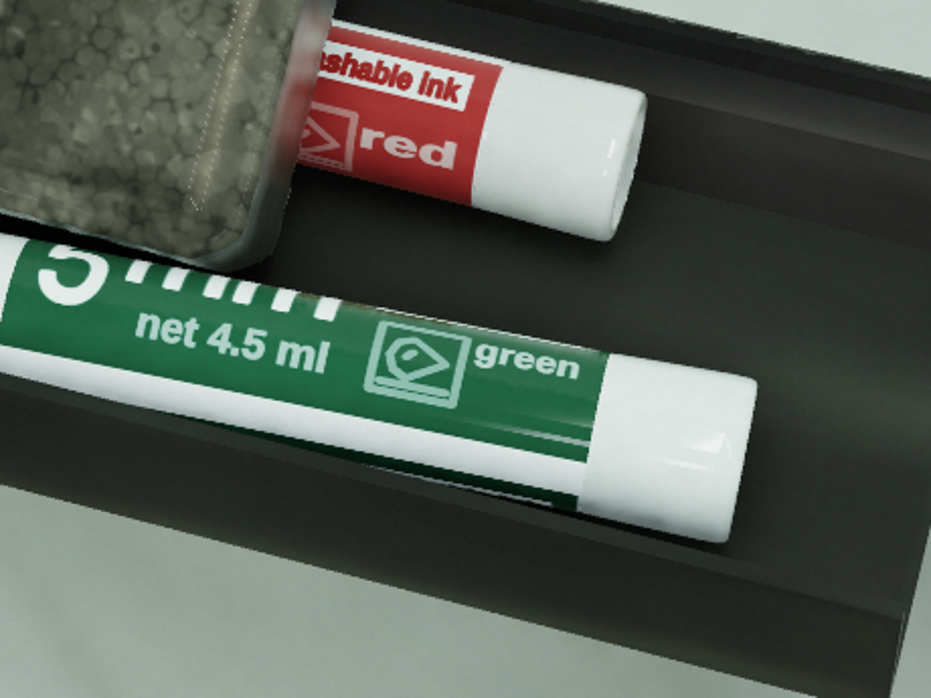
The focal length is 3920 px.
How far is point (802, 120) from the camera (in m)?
0.459
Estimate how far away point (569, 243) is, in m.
0.461
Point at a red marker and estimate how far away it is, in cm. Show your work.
Location: (379, 98)
Edge pixels: (456, 202), (491, 57)
Apparent size = √((491 − 456)² + (202 − 57)²) = 149 px
Real size ≈ 1.7 cm
Depth = focal length × real size / apparent size = 3920 × 1.7 / 149 = 44.7 cm
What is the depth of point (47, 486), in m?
0.429
